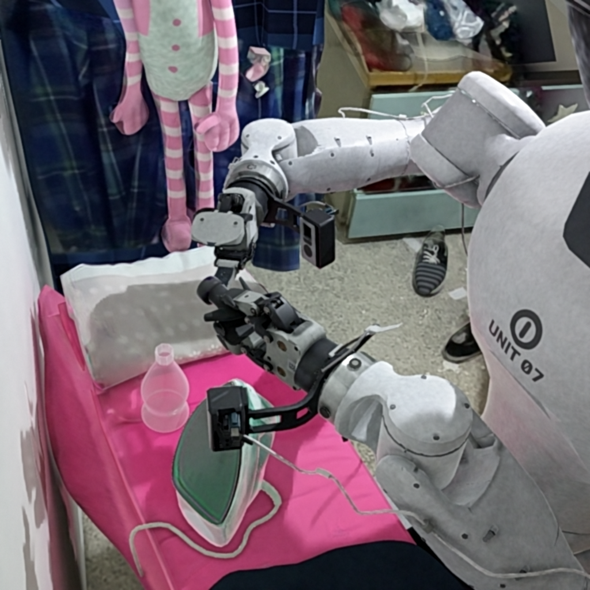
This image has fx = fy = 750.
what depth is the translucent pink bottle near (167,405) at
40.6 in from the camera.

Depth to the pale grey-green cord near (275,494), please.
Close to 39.9 in.

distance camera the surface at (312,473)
Close to 28.0 in.

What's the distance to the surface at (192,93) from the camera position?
Depth: 47.8 in.

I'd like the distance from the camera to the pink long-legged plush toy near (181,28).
42.8 in or so.

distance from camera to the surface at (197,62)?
That's 45.3 in.

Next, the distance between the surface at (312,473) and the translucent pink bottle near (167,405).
I get 14.7 in.

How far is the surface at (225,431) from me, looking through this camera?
Depth: 27.7 in.

